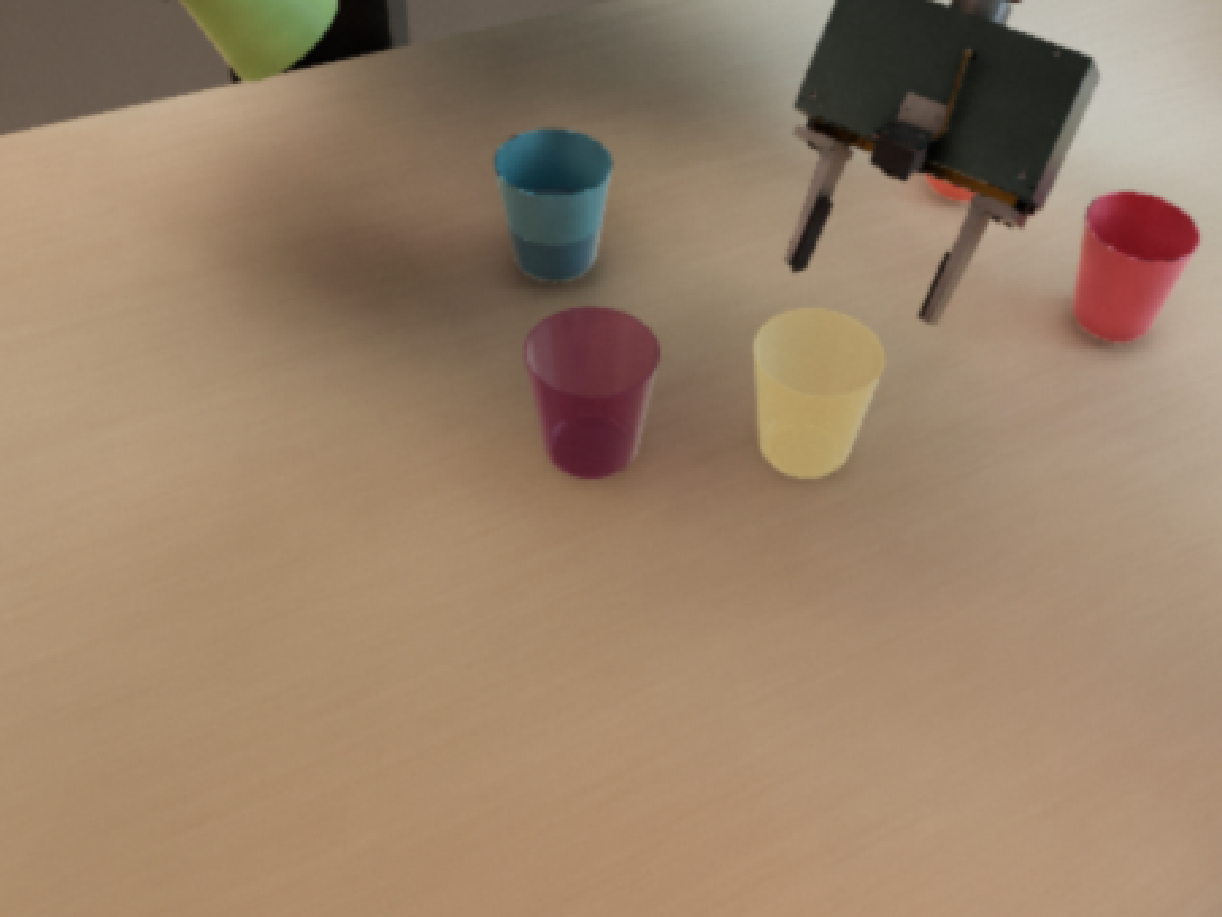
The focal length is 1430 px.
How far should the jaws open to grab the blue cup at (566, 163)? Give it in cm. A rough figure will do. Number only. Answer: 7
In this picture, how far from the camera is the yellow cup at (831, 358)? Give it in cm. A rough figure will do. Number only. Answer: 88
How wide is the pink cup at (1117, 288), so I know how far to open the claw? Give it in cm. A rough figure will do. Number only. Answer: 7
Any idea how wide the purple cup at (604, 426) is? Give it in cm. A rough figure will do. Number only. Answer: 7
The yellow cup at (831, 358) less wide than 5 centimetres? Return a boolean. Answer: False
Please, the length of the pink cup at (1117, 288)? Give it in cm. A rough figure will do. Number only. Answer: 10
depth of the purple cup at (604, 426)
Give it in cm. A rough figure will do. Number only. Answer: 81
